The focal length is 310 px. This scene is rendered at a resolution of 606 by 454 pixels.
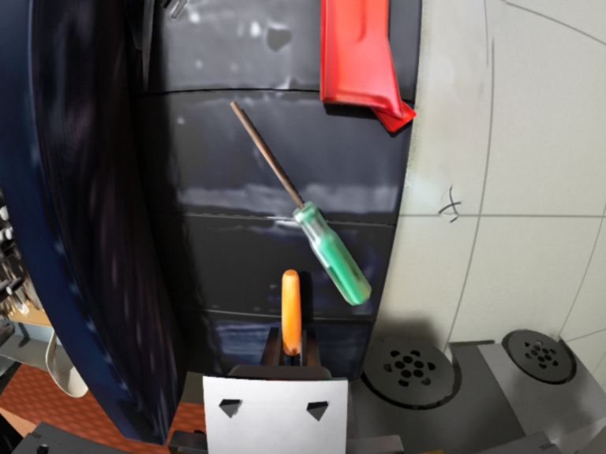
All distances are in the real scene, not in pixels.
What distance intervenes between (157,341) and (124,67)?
0.123m

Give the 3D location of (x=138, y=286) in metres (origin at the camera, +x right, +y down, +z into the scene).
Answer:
(-0.068, 0.025, 0.116)

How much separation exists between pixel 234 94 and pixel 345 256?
0.085 m

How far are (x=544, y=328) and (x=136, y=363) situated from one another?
0.918 metres

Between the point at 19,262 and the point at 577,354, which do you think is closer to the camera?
the point at 19,262

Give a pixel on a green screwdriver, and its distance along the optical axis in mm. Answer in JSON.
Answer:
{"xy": [344, 273], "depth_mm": 138}

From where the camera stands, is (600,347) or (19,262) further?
(600,347)

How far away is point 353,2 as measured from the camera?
0.314 feet

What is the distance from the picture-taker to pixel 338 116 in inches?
4.91

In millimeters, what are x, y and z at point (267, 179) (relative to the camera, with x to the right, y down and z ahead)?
(-16, -21, 136)

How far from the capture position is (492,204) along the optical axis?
1.665 feet

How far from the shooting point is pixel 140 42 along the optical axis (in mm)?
106

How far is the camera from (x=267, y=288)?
0.516 ft

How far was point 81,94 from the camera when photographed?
0.078 meters

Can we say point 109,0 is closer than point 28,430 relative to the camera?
Yes

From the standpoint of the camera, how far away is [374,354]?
1.775 feet

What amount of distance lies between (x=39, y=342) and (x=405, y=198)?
52.3cm

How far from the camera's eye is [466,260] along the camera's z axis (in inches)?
21.72
